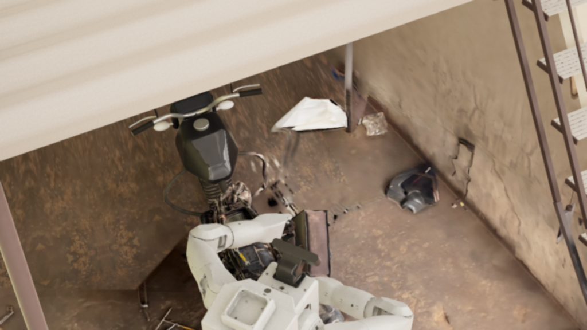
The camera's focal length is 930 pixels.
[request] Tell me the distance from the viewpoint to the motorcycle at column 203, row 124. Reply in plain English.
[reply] About 4.72 m from the camera.
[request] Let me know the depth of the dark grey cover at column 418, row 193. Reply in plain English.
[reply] 5.50 m.
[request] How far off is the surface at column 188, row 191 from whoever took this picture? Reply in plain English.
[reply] 5.66 m, roughly.
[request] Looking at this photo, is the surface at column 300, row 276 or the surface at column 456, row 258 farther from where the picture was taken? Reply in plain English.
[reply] I think the surface at column 456, row 258.
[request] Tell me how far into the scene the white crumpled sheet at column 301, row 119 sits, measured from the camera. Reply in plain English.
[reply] Its depth is about 5.83 m.
